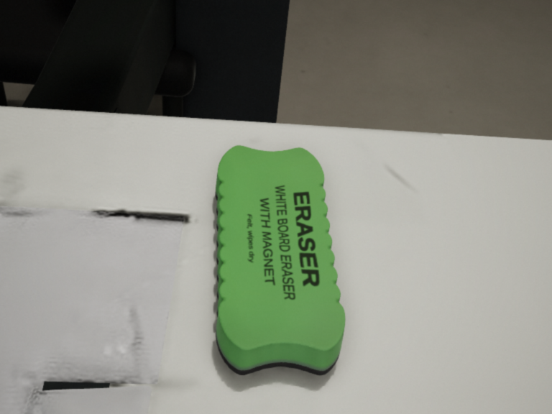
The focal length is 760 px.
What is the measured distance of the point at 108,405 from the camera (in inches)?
11.67

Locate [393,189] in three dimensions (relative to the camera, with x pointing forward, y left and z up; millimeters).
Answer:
(400, -62, 9)

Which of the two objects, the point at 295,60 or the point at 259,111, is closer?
the point at 259,111

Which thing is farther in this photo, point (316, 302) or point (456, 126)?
point (456, 126)

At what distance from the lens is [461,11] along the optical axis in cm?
200.2

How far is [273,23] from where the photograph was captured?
3.121ft

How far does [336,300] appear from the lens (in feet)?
1.05

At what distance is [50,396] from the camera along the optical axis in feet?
0.97

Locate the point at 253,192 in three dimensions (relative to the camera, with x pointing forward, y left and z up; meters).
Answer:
(0.364, 0.011, 0.007)

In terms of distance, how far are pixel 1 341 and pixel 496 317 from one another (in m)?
0.22

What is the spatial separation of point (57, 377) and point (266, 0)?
2.319ft

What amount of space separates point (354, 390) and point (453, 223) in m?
0.12

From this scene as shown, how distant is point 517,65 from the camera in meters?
1.84

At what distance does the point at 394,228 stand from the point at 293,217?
5.8 cm

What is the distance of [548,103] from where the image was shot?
5.711 feet

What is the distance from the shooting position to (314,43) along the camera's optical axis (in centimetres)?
183.3

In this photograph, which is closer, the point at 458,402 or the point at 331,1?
the point at 458,402

